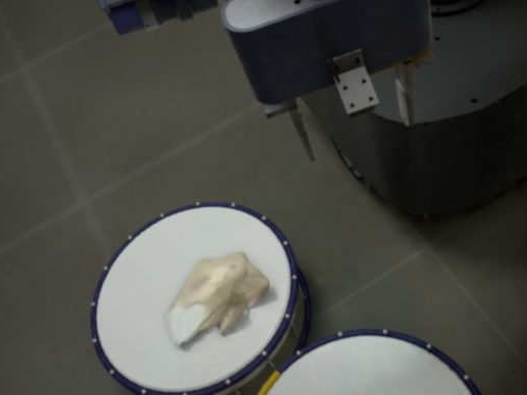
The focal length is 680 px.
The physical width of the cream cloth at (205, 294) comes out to 0.19 meters.
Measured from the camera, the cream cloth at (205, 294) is 1.25 meters away.
